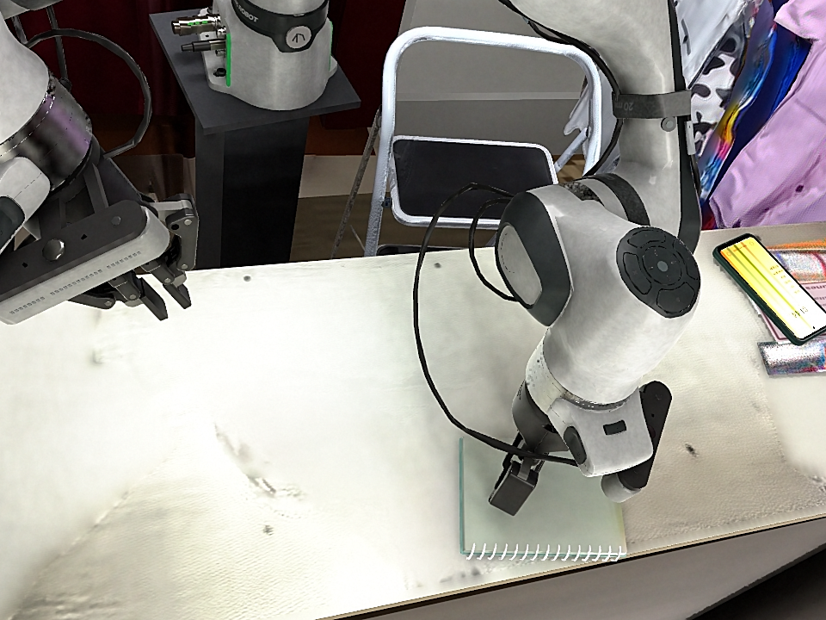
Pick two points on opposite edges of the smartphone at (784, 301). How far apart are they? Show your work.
Real size ≈ 17.1 cm
Endpoints: (727, 241), (817, 336)
Size in the image = √((817 - 727)² + (336 - 241)²) = 131 px
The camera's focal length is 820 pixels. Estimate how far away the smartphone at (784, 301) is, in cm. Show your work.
Depth = focal length · real size / size in the image = 820 · 17.1 / 131 = 107.0 cm
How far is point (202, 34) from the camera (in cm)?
114.3
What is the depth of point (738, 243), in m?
1.130
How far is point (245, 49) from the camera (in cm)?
104.5
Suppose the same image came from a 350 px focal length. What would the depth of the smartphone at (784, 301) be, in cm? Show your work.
Depth = focal length · real size / size in the image = 350 · 17.1 / 131 = 45.7 cm
